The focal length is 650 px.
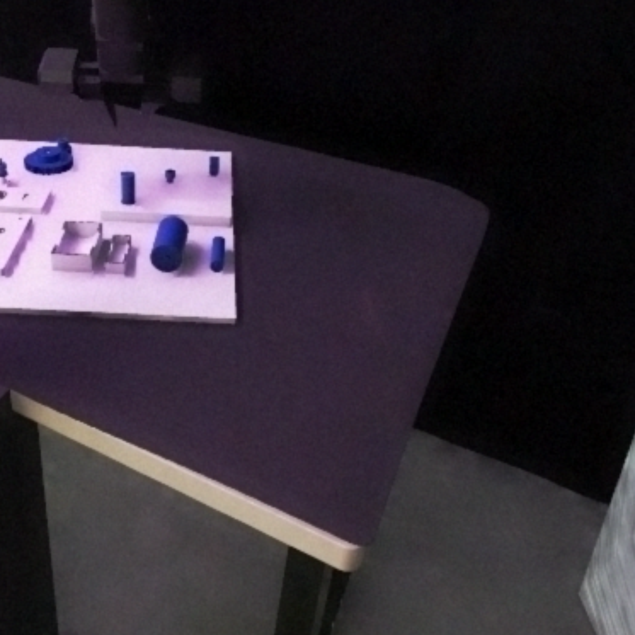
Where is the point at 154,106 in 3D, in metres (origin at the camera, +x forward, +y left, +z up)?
(0.693, 0.184, 0.238)

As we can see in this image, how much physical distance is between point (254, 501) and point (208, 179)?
0.449 m

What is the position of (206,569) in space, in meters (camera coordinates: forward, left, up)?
(1.265, 0.210, -0.444)

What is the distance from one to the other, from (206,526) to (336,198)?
77.5cm

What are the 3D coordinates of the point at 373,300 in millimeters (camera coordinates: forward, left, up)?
(668, -52, 21)

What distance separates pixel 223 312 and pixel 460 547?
968mm

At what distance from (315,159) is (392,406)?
0.485 meters

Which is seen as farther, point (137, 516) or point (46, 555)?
point (137, 516)

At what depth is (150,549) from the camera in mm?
1273

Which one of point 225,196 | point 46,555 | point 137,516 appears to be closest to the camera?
point 46,555

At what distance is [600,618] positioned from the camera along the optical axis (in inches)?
51.02

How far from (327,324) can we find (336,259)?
0.382 ft

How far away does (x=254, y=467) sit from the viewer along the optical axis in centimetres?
48.4

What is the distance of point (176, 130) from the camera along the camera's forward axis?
0.961m

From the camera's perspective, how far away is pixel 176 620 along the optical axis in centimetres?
118.4

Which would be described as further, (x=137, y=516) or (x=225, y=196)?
(x=137, y=516)

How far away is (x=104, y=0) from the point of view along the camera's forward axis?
58.2 cm

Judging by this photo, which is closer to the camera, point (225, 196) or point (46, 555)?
point (46, 555)

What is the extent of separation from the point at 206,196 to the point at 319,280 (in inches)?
7.14

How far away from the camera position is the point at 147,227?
70.7 cm

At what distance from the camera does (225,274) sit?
655mm

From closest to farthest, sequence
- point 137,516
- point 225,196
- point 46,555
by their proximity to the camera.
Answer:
1. point 46,555
2. point 225,196
3. point 137,516

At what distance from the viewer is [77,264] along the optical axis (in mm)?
616
